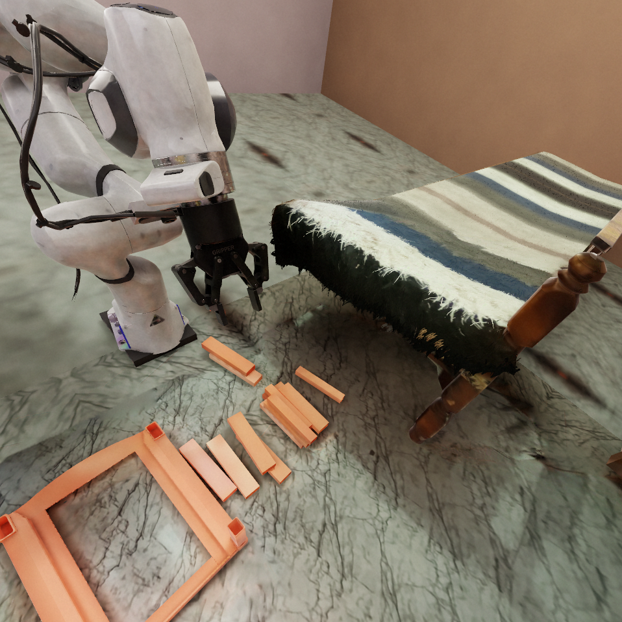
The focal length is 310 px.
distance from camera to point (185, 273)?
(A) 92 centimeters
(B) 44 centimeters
B
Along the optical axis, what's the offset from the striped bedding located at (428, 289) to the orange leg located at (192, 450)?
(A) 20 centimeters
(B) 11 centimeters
B
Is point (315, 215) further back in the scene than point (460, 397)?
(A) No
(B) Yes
B
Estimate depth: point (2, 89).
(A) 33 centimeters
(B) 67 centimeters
B
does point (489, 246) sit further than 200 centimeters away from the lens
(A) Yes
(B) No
B
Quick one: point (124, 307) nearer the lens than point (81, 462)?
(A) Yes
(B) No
B
